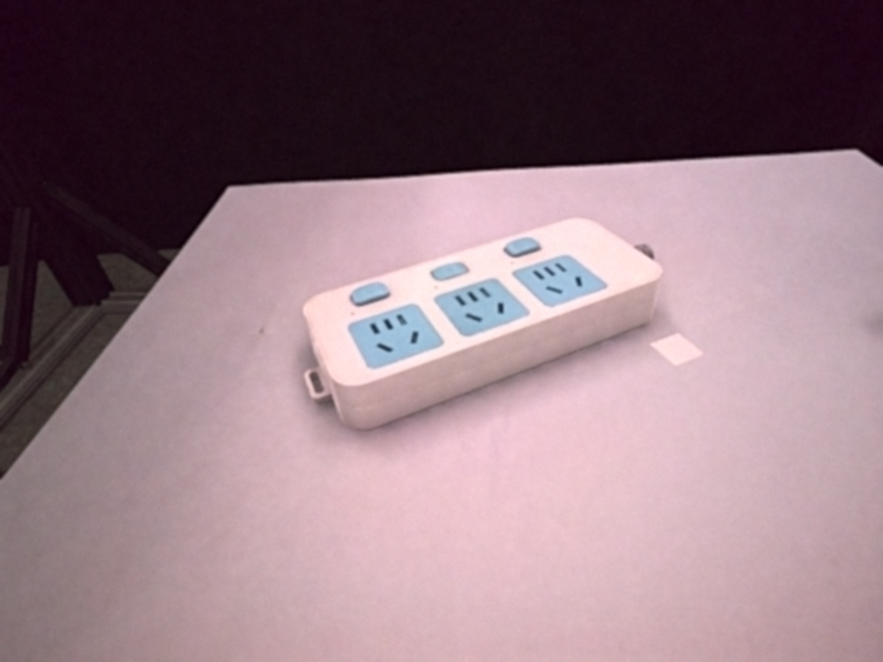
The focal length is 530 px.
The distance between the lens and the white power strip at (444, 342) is 22.0 cm.
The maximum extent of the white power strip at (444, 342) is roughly 17.6 cm.
